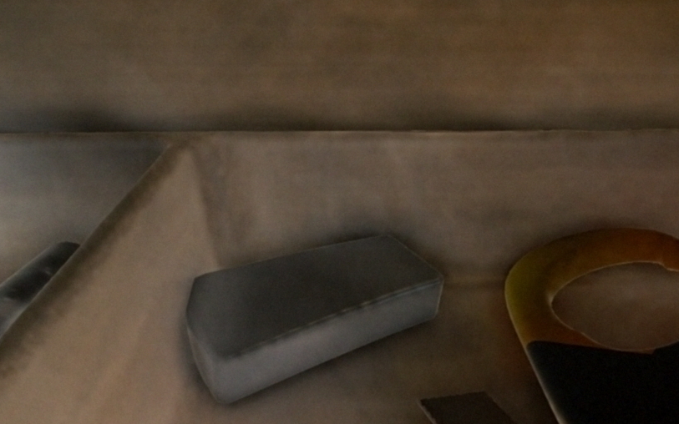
[INFO] sensor-to-grey slab at pixel (327, 300) distance (cm): 13
[INFO] the surface at (180, 291) depth (cm): 13
[INFO] range to the surface at (220, 176) (cm): 16
[INFO] 3D distance between the grey slab at pixel (327, 300) and the surface at (245, 28) (cm): 8
[INFO] depth of the surface at (341, 66) (cm): 16
[INFO] distance from camera to the surface at (255, 42) (cm): 16
